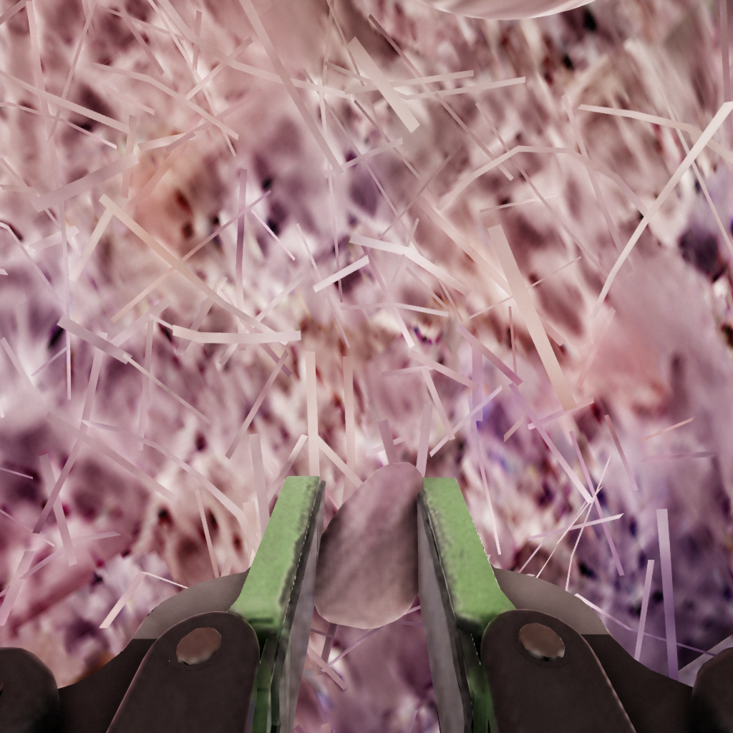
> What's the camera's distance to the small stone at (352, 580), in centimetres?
Approximately 7.7 cm.
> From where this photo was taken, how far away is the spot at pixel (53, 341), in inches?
Approximately 6.9 in.
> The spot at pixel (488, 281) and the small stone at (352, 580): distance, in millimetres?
Approximately 138 mm.
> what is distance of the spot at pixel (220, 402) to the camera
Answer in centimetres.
Approximately 16.8 cm.
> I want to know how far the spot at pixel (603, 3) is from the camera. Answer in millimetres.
Approximately 178 mm.
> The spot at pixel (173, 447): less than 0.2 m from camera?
Yep.
